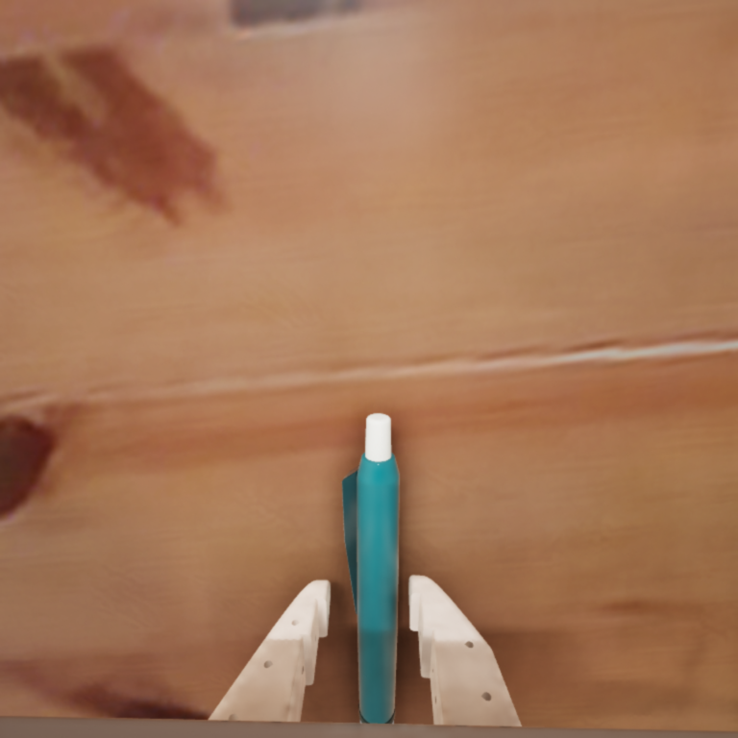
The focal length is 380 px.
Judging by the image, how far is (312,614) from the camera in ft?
0.277

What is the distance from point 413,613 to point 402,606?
21mm

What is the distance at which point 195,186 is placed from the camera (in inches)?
3.35

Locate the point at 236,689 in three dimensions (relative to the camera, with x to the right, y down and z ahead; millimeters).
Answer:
(-24, 58, 68)

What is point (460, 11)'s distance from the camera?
0.076 meters

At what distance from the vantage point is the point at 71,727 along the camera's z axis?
2.3 centimetres

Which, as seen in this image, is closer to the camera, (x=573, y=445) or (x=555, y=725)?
(x=573, y=445)

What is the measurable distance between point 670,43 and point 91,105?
121 millimetres

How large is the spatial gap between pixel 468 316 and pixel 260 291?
0.163 ft

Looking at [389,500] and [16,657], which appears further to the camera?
[16,657]

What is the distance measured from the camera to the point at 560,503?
0.102m

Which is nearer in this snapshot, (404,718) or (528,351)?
(528,351)

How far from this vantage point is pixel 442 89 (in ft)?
0.262

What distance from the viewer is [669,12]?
0.076 metres

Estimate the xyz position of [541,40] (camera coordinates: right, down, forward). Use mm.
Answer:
(35, -67, 77)

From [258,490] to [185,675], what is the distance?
0.070m

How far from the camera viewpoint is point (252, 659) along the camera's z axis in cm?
7.4
